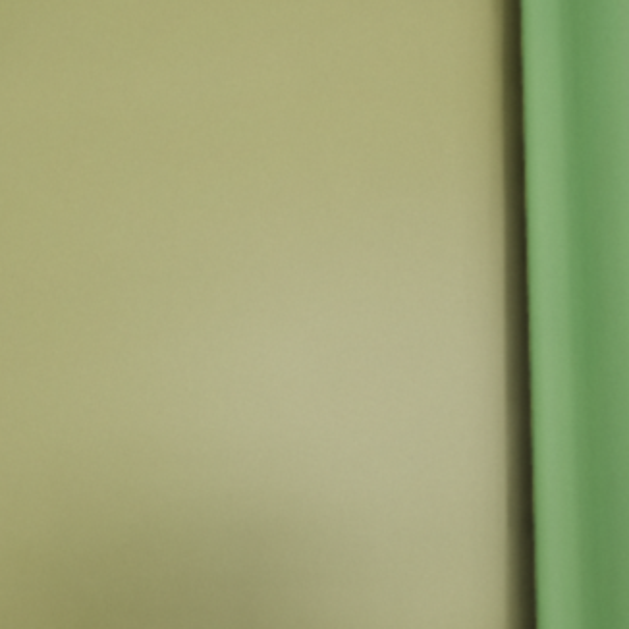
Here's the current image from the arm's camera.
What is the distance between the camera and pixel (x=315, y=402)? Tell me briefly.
Estimated at 109 millimeters.
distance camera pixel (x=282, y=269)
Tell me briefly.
Somewhere near 111 millimeters.
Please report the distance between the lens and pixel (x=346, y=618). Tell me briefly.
I'd say 106 millimeters.
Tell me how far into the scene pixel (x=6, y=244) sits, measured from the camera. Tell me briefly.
Roughly 112 millimeters.
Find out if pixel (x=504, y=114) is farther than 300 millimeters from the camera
no
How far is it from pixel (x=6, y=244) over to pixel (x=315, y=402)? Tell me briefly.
Estimated: 33 millimeters.
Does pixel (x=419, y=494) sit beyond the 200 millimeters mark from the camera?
no
